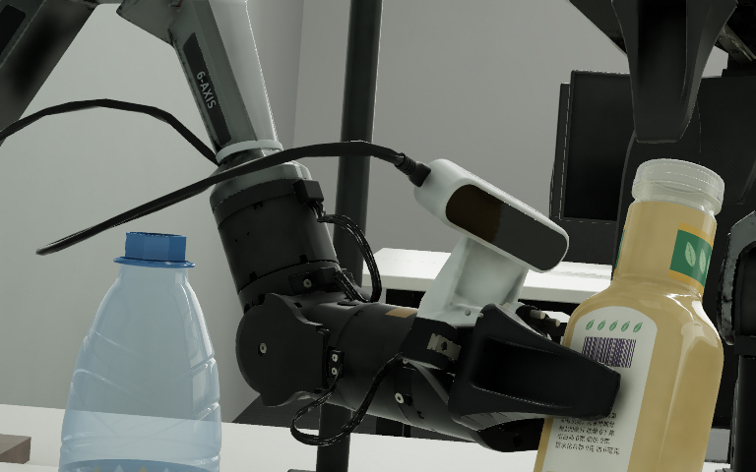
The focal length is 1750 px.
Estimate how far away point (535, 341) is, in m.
0.763
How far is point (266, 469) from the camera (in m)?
1.335
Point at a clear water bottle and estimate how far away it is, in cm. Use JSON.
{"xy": [128, 414], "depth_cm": 68.0}
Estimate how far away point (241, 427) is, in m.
1.544
